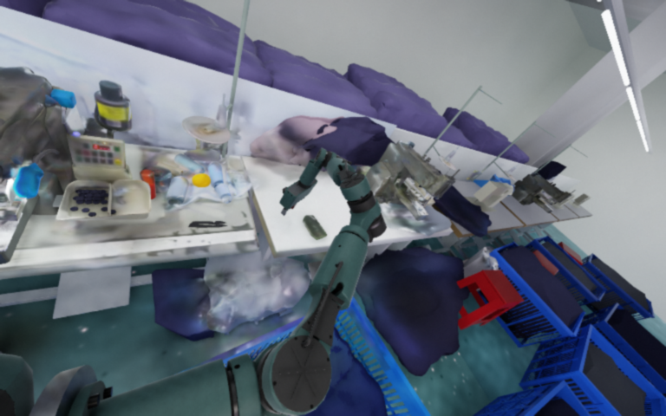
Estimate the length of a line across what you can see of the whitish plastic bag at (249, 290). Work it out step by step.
True size: about 49.5 cm
Edges: (209, 297), (309, 282)
Apparent size = sqrt((309 - 209)^2 + (297 - 282)^2) = 101 px
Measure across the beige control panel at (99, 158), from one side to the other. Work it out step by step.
True size: about 12.1 cm
Edges: (99, 136), (100, 179)
Apparent size = sqrt((100 - 99)^2 + (179 - 136)^2) = 43 px
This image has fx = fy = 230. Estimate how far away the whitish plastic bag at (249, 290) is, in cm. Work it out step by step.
Distance = focal length * true size / apparent size = 230 * 49.5 / 101 = 112.7 cm
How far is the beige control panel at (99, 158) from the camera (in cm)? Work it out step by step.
Distance = focal length * true size / apparent size = 230 * 12.1 / 43 = 64.7 cm
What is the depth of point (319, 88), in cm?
119.5
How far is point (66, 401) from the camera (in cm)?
19.1
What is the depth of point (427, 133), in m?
1.720
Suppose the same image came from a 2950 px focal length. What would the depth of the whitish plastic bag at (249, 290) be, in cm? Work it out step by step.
Distance = focal length * true size / apparent size = 2950 * 49.5 / 101 = 1445.8 cm
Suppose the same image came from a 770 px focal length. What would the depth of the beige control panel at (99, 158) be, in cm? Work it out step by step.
Distance = focal length * true size / apparent size = 770 * 12.1 / 43 = 216.7 cm
